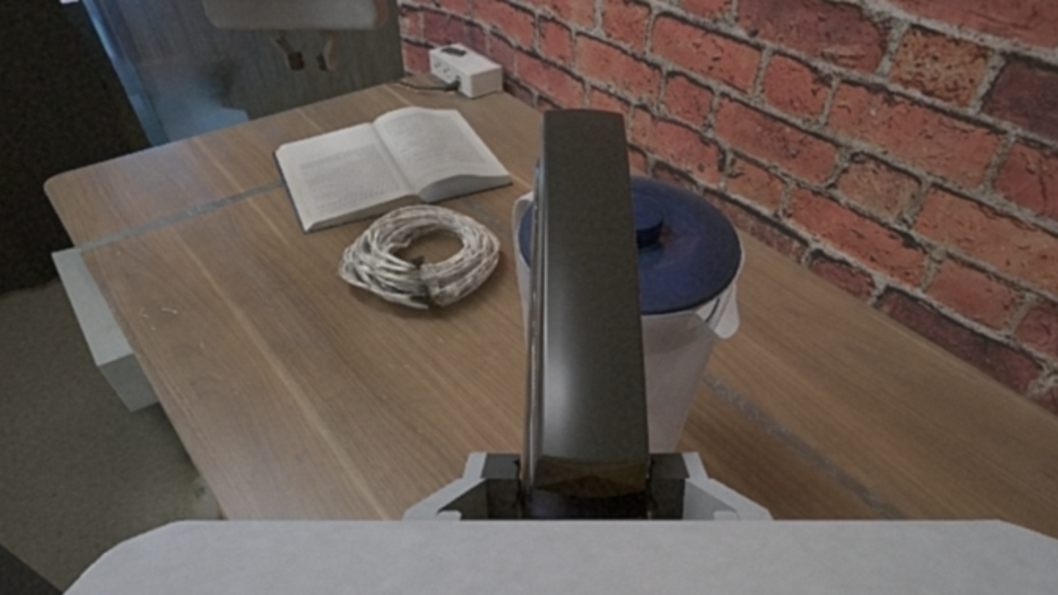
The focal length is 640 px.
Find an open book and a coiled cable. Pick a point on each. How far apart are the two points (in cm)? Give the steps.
Open book: at (411, 162), depth ~ 95.5 cm
Coiled cable: at (373, 241), depth ~ 78.8 cm
Gap in the image plane ~ 14.9 cm
Depth gap = 95.5 - 78.8 = 16.7 cm
Distance = sqrt(gap in the image plane**2 + depth gap**2) = sqrt(14.9**2 + 16.7**2) = 22.4 cm
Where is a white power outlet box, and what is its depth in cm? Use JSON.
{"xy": [454, 60], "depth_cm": 117.9}
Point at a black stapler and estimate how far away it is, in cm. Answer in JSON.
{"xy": [564, 479], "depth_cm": 16.9}
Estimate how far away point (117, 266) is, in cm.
81.3
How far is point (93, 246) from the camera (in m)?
0.839
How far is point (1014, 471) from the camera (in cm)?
64.7
